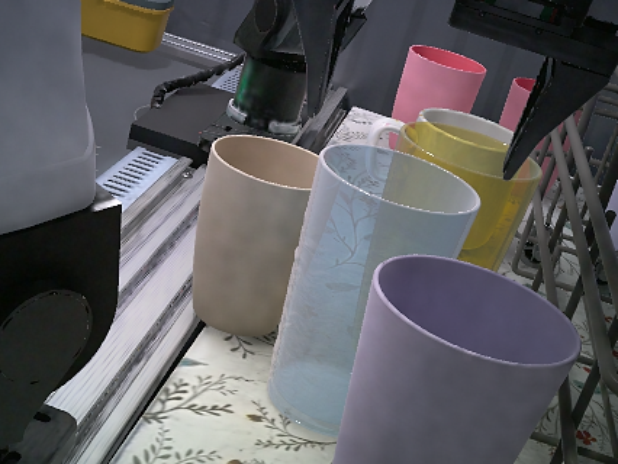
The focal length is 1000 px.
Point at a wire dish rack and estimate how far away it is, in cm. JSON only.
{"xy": [534, 235], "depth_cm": 79.9}
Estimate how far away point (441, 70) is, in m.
0.947
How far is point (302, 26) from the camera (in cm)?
44.3
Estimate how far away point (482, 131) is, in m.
0.840
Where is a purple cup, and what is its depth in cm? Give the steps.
Pixel: (422, 366)
Opposite edges: (355, 353), (553, 396)
Span in the image = sqrt((553 - 355)**2 + (396 - 353)**2) = 203 px
Actual span ~ 7.9 cm
Depth = focal length * actual span / span in the image = 1000 * 7.9 / 203 = 38.9 cm
